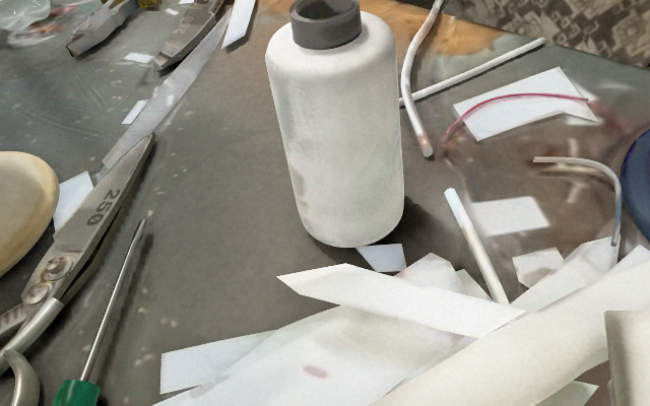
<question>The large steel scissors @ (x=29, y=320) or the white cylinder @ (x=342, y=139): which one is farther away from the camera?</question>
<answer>The large steel scissors.</answer>
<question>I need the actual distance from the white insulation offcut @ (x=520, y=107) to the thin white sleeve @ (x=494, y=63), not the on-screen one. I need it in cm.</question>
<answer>5.3 cm.</answer>
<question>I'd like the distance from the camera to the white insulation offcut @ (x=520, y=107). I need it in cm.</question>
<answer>30.7 cm.</answer>
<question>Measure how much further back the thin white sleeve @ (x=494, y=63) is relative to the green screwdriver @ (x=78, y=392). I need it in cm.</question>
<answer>14.2 cm.</answer>
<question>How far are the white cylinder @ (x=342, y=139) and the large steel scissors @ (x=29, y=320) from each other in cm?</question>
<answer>18.9 cm.</answer>
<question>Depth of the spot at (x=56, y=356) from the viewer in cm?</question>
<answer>23.1 cm.</answer>
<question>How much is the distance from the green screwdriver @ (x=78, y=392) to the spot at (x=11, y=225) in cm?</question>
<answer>13.9 cm.</answer>
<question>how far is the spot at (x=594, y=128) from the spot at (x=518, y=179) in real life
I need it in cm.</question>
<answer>7.0 cm.</answer>
